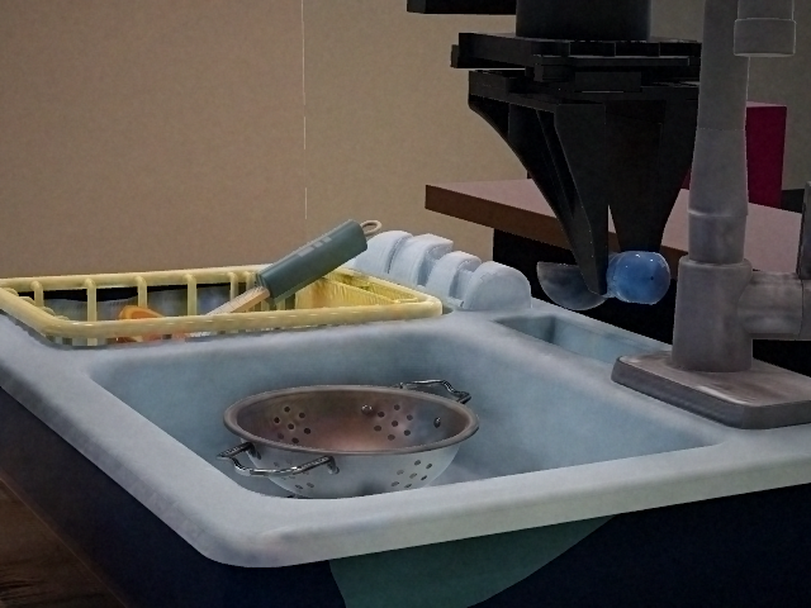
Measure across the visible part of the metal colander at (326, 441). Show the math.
True size ≈ 9.0 cm
Edge pixels: (235, 446), (472, 435)
Apparent size = sqrt((472 - 235)^2 + (446 - 435)^2) = 237 px
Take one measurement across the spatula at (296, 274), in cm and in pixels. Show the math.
True size ≈ 1.8 cm
Edge pixels: (285, 256), (304, 287)
Apparent size = sqrt((304 - 285)^2 + (287 - 256)^2) = 36 px
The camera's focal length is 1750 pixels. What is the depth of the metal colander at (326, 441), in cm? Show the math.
Distance from the camera = focal length * true size / apparent size = 1750 * 9.0 / 237 = 66.5 cm
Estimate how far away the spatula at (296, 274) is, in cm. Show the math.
Distance from the camera = focal length * true size / apparent size = 1750 * 1.8 / 36 = 87.5 cm
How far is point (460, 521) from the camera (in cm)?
52.1
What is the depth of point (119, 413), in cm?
61.4
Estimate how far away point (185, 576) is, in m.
0.570
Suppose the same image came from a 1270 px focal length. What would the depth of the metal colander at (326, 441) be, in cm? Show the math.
Distance from the camera = focal length * true size / apparent size = 1270 * 9.0 / 237 = 48.2 cm
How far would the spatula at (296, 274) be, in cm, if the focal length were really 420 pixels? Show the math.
Distance from the camera = focal length * true size / apparent size = 420 * 1.8 / 36 = 21.0 cm
